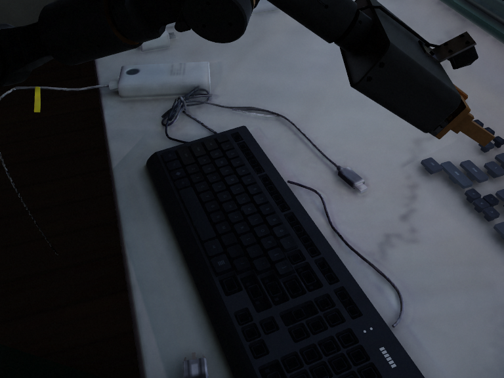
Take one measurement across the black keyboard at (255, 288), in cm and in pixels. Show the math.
True size ≈ 15.6 cm
Endpoints: (210, 321), (326, 239)
Size in pixels = √((326 − 210)² + (321 − 239)²) = 142 px
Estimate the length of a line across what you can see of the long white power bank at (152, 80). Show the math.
True size ≈ 14.7 cm
Endpoints: (118, 82), (209, 77)
Size in pixels = √((209 − 118)² + (82 − 77)²) = 91 px
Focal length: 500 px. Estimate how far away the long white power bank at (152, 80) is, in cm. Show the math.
Distance = focal length × true size / size in pixels = 500 × 14.7 / 91 = 80.8 cm
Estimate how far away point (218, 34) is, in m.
0.39
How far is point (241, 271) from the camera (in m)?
0.53
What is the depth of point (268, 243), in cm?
55.7
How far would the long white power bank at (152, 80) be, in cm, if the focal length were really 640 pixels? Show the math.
Distance = focal length × true size / size in pixels = 640 × 14.7 / 91 = 103.4 cm
